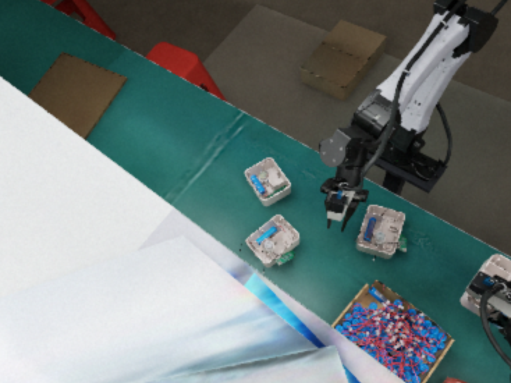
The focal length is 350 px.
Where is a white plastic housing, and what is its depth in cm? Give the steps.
Position in the image: (393, 236)
Opposite edges: (361, 227), (407, 239)
Size in pixels = sqrt((407 - 361)^2 + (239 - 227)^2) = 48 px
True size ≈ 12.5 cm
Distance from the camera = focal length * true size / size in pixels = 350 * 12.5 / 48 = 91.1 cm
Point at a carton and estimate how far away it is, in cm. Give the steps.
Position in the image: (336, 77)
Opposite edges: (318, 88), (366, 29)
Size in pixels = sqrt((366 - 318)^2 + (88 - 29)^2) = 76 px
True size ≈ 42.0 cm
Distance from the camera = focal length * true size / size in pixels = 350 * 42.0 / 76 = 193.4 cm
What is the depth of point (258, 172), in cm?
109.5
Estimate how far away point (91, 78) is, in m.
1.40
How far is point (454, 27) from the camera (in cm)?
63.5
